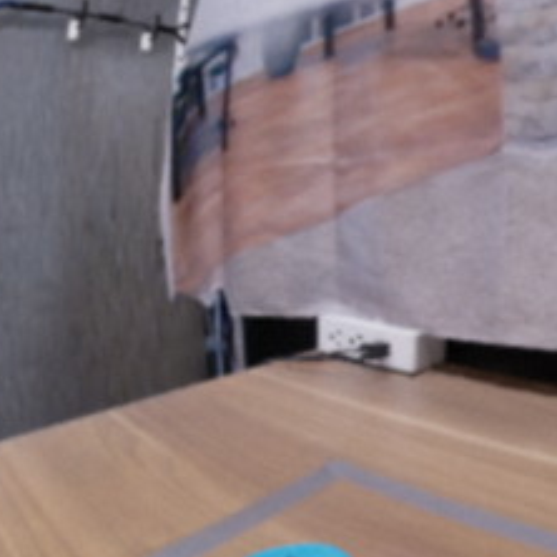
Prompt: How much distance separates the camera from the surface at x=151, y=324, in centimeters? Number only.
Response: 169.6

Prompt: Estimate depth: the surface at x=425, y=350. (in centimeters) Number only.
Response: 48.6

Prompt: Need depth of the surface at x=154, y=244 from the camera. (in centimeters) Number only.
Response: 168.2

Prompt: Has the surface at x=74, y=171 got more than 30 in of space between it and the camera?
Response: yes

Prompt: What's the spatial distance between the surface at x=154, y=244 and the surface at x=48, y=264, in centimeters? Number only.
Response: 39.7

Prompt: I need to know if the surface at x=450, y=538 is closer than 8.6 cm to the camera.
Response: no

